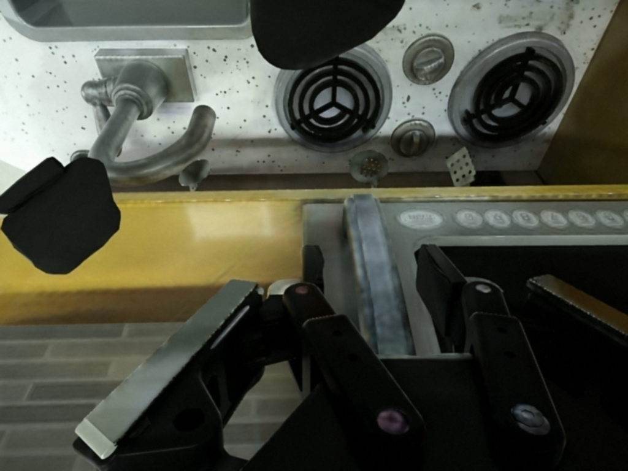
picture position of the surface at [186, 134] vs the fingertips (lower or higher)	higher
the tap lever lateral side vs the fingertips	left
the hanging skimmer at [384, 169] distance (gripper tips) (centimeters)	27
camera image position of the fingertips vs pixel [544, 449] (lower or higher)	higher
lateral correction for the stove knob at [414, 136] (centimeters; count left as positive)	-11
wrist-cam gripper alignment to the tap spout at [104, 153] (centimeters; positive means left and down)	+18, -2
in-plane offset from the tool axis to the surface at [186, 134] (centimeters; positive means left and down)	+12, -4
